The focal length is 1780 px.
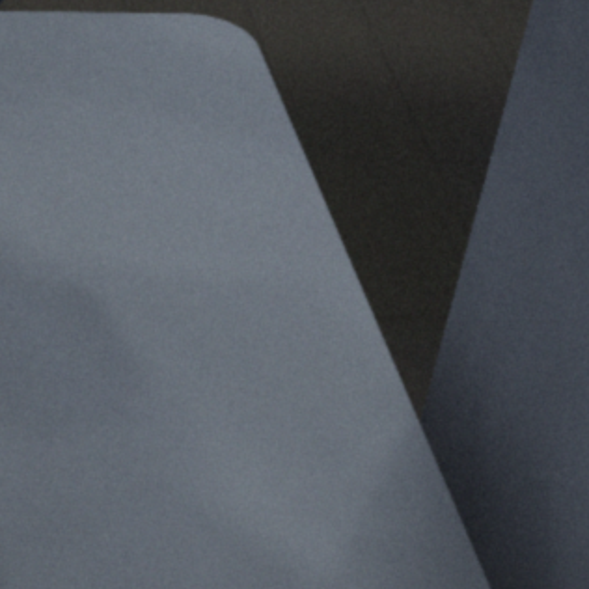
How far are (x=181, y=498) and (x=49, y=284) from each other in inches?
4.77

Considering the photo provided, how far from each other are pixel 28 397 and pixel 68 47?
245mm

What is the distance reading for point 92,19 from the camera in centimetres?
82.9

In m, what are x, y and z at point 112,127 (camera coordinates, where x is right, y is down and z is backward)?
(-0.077, -0.071, -0.758)

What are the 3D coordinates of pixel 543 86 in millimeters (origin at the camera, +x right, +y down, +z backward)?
(78, -65, -567)

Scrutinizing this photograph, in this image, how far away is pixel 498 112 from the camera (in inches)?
93.67

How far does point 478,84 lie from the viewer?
243.1cm

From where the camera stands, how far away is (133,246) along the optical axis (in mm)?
691

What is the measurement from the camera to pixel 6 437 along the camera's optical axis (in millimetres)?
593

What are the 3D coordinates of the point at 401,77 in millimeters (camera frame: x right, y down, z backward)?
(143, -291, -2416)

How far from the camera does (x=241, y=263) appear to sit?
2.274 ft

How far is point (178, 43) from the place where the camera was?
0.823m

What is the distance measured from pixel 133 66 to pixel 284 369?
214 mm

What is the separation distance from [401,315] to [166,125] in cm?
123.8

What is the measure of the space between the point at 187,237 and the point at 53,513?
0.548 ft

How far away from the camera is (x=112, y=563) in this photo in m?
0.554

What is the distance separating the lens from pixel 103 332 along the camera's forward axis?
2.118 ft
